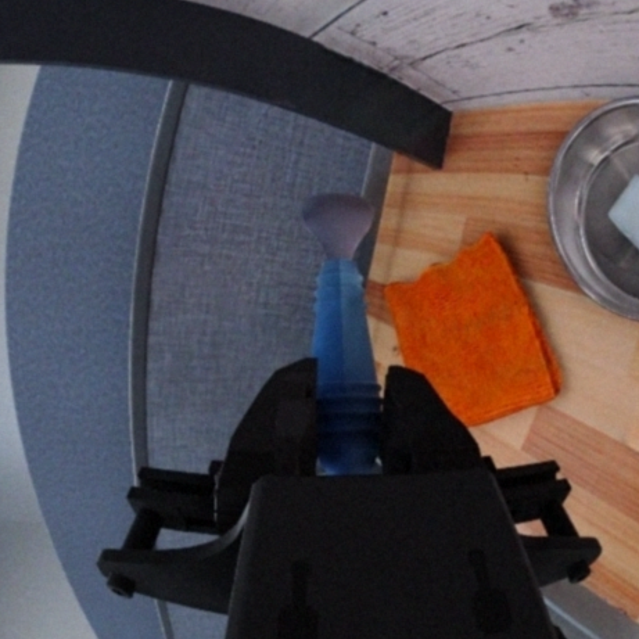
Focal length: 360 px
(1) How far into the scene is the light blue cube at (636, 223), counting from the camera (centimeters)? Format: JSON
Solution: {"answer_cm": 10.4}
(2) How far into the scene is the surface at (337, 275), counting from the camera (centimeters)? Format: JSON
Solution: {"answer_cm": 13.9}
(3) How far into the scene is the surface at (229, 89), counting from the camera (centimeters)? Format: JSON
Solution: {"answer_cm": 15.3}
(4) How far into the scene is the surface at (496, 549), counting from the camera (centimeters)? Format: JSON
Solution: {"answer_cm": 2.7}
